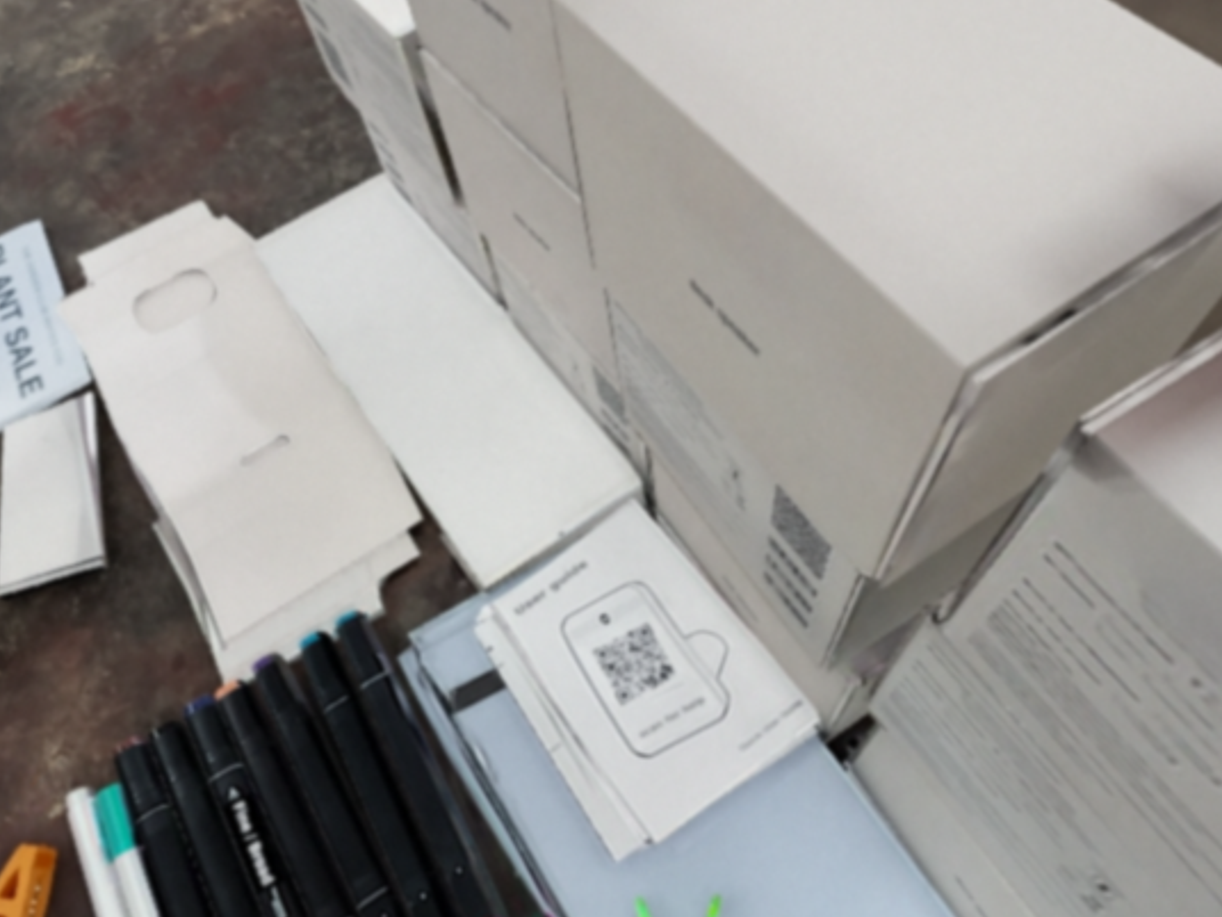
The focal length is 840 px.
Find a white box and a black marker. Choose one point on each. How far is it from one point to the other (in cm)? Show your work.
White box: at (899, 299), depth ≈ 13.2 cm
Black marker: at (311, 774), depth ≈ 34.9 cm
Gap across the image ≈ 22.2 cm
Depth gap = 34.9 - 13.2 = 21.7 cm
Distance = sqrt(gap across the image^2 + depth gap^2) = sqrt(22.2^2 + 21.7^2) = 31.0 cm
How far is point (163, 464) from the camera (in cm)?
42.9
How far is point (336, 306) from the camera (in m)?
0.453
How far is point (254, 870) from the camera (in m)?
0.334
